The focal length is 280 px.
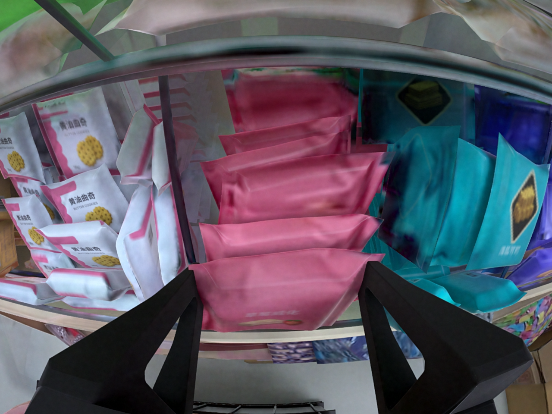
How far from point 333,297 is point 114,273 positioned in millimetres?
137

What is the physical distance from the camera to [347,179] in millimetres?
130

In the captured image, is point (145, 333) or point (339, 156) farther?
point (339, 156)

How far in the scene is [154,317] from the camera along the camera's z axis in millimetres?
70

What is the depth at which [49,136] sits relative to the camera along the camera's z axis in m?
0.148

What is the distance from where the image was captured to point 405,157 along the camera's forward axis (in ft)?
0.578

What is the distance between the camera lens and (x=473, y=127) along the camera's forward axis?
164 mm

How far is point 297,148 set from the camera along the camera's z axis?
5.52 inches

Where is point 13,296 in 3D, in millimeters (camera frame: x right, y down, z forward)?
(-198, 67, 142)

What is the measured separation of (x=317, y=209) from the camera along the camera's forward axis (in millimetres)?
137

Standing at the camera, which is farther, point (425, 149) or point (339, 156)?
point (425, 149)

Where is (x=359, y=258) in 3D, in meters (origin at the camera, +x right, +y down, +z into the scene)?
(0.031, 0.019, 0.102)

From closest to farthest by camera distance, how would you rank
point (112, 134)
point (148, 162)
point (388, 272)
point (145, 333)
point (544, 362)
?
point (145, 333)
point (388, 272)
point (148, 162)
point (112, 134)
point (544, 362)

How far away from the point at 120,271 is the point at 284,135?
0.450 feet

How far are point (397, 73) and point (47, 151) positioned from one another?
0.256m

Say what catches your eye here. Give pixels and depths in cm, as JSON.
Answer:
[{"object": "pink snack packet", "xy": [307, 294], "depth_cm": 10.5}, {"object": "teal wafer packet", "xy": [523, 194], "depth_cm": 10.4}]

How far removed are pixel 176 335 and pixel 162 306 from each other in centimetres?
3.0

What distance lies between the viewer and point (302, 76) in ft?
0.462
